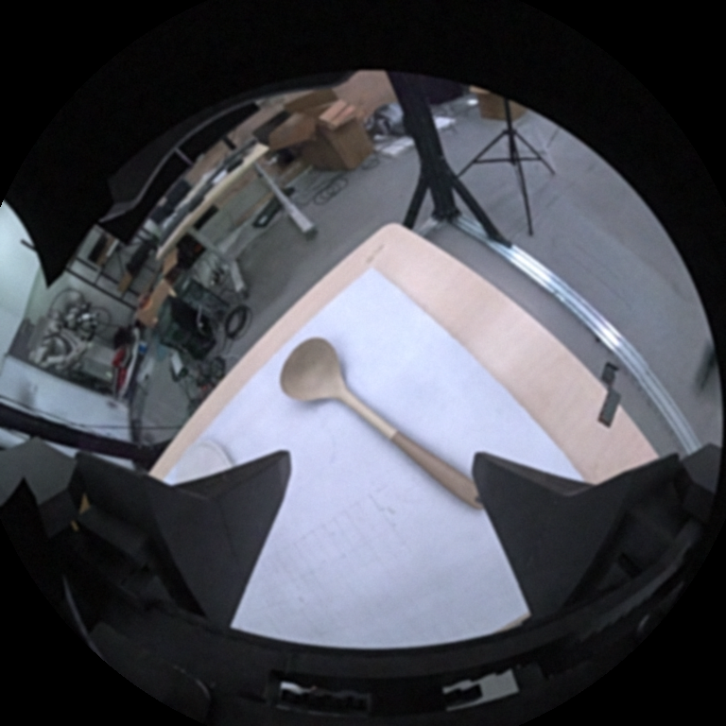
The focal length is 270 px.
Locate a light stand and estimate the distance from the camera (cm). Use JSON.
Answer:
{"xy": [509, 133], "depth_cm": 75.6}

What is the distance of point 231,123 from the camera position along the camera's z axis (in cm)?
96.0

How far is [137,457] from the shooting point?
3.543 ft

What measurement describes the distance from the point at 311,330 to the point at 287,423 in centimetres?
14.5

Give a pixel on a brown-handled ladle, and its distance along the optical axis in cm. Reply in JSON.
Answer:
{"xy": [310, 367], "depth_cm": 37.4}

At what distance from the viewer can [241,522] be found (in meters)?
0.062

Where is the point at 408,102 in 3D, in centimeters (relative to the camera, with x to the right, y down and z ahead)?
(16.3, -92.4, 64.0)

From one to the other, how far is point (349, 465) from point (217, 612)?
0.927ft

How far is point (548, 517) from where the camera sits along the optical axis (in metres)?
0.053

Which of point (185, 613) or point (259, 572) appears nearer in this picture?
point (185, 613)

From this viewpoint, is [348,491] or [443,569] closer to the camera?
[443,569]

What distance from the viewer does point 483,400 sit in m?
0.282

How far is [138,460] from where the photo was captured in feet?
3.486

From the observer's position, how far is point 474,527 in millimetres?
238

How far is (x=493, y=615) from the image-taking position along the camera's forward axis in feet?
0.604

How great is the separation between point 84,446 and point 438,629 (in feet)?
5.216

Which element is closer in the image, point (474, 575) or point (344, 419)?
point (474, 575)

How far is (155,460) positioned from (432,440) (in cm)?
164.0

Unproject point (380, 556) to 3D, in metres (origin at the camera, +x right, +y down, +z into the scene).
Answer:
(0.020, 0.226, 0.263)
